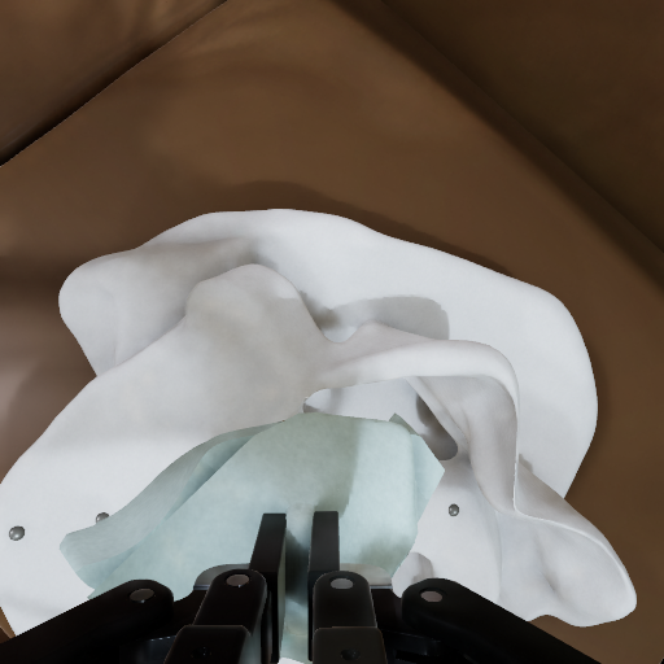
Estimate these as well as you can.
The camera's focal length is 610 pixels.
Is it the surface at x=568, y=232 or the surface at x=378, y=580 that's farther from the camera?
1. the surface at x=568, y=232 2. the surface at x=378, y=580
1

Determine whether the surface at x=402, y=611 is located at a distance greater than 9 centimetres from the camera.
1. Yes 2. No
1

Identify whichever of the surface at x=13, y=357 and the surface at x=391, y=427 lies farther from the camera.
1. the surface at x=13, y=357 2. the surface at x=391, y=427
1

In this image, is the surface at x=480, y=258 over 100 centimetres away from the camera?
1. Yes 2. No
2

